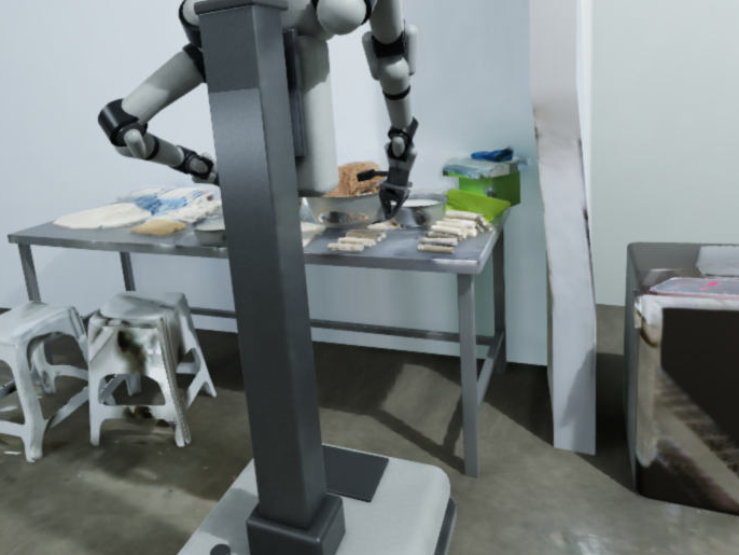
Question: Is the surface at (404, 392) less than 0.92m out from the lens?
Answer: No.

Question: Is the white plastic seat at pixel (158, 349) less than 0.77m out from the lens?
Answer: No.

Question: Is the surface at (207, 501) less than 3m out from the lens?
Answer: Yes.

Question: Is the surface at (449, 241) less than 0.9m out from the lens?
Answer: No.

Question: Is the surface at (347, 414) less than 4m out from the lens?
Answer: Yes.

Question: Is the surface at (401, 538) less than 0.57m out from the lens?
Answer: No.

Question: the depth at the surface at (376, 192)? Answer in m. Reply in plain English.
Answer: The camera is 1.78m from the surface at (376, 192).

